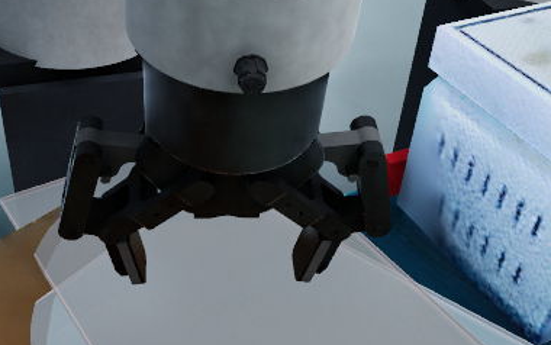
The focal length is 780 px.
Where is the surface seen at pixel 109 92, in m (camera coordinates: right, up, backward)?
(-0.131, 0.063, -0.607)

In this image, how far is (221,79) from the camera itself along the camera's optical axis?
0.874 feet

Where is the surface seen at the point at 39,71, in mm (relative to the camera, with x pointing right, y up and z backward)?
(-181, 77, -586)

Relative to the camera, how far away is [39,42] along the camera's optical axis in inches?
22.63

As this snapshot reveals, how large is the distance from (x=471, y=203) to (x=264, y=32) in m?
0.220

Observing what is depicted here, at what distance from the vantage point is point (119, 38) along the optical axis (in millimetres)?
591

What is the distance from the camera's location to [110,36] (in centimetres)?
58.6

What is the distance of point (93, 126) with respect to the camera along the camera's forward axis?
338 mm

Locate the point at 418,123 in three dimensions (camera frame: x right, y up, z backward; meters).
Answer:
(0.081, 0.028, -0.459)

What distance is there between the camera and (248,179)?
0.343m

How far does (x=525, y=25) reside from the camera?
16.96 inches

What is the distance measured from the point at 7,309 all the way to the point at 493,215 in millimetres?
255

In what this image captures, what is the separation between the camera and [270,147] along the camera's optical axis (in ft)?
0.991

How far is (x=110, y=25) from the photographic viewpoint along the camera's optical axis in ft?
1.911

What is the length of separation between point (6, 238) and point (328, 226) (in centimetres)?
17.5

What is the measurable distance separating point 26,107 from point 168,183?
0.289 meters

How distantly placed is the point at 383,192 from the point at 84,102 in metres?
0.320
